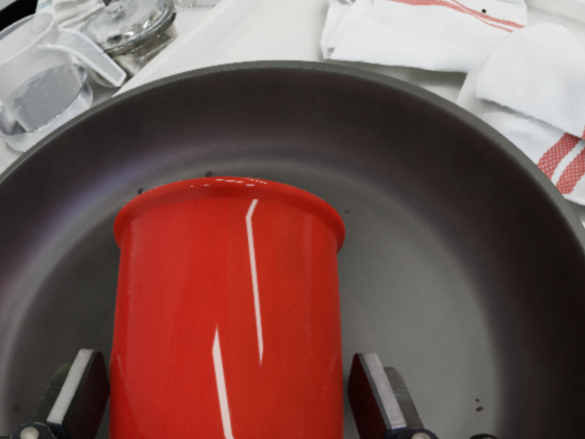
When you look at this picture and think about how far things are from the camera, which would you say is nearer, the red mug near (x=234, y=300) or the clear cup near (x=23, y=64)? The red mug.
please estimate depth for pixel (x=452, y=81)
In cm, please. 27.6 cm.
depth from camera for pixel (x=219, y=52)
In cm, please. 33.0 cm.
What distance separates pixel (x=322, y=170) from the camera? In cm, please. 23.5 cm.
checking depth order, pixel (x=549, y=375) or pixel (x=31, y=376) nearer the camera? Pixel (x=549, y=375).
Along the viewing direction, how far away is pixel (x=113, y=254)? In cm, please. 22.0 cm.
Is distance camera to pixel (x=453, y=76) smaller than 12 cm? No.
